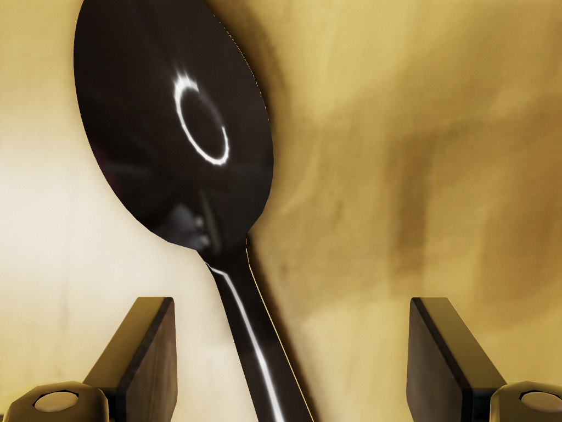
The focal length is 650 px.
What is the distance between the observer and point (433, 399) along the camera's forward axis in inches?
4.05

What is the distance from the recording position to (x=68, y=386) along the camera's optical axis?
0.270 feet

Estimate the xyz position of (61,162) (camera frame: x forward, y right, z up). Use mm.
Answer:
(131, -44, 10)

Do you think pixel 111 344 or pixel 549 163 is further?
pixel 549 163

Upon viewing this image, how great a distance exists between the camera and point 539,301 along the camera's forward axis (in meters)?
0.142

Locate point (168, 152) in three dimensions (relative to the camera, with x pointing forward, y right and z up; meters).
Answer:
(0.130, -0.023, 0.012)

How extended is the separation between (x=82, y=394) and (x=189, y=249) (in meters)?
0.058

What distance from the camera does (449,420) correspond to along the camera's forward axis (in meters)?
0.092

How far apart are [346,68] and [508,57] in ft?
0.107

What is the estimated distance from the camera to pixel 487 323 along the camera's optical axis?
0.468 feet

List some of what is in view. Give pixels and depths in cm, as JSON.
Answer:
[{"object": "black spoon", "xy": [207, 171], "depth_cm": 13.2}]

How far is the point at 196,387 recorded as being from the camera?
14.4 centimetres

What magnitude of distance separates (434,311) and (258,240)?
0.133ft

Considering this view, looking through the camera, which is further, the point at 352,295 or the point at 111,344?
the point at 352,295

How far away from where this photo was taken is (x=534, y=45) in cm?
12.9

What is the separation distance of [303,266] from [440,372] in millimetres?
47

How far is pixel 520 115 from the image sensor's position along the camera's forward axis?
0.132 metres

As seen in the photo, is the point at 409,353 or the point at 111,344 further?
the point at 409,353
